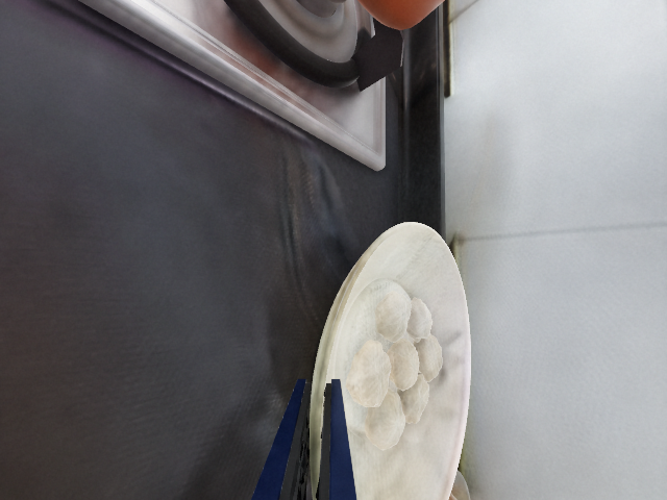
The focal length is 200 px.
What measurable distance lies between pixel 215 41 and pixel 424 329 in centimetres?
24.7

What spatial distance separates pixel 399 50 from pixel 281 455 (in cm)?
28.7

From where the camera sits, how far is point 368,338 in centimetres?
12.3

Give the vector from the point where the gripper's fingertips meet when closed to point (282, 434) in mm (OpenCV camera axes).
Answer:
(-8, -15, -24)

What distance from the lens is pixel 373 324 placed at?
12.8 centimetres

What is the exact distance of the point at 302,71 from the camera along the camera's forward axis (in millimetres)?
169

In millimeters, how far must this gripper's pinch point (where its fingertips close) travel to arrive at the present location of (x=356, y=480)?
56

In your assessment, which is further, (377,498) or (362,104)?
(362,104)

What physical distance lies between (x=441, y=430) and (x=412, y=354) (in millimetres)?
69

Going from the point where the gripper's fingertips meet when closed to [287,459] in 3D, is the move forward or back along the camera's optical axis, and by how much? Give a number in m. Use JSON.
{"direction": "back", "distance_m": 0.031}

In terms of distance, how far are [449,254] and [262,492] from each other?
0.536ft

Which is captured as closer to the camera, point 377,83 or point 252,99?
point 252,99

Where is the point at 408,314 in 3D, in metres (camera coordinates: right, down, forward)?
(0.050, 0.043, 0.132)

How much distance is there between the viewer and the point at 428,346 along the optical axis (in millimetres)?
154

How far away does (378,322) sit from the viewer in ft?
0.405

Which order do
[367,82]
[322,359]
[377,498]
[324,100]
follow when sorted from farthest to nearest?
1. [367,82]
2. [324,100]
3. [377,498]
4. [322,359]

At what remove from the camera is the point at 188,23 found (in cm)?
11.7

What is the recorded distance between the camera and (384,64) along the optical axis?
0.199m

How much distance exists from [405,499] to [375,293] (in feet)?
0.377

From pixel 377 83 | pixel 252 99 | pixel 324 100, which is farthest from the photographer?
pixel 377 83

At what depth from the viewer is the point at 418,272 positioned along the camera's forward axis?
0.527 ft

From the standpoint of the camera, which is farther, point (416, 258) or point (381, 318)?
point (416, 258)

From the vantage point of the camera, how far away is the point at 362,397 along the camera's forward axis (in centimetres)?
10.0

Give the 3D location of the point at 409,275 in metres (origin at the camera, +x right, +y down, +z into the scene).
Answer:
(0.061, 0.021, 0.157)

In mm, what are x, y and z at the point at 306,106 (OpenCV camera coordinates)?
(-23, -123, 168)

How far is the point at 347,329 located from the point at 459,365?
127 mm

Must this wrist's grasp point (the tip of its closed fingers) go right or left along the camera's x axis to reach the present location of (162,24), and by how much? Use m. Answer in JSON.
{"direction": "left", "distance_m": 0.086}
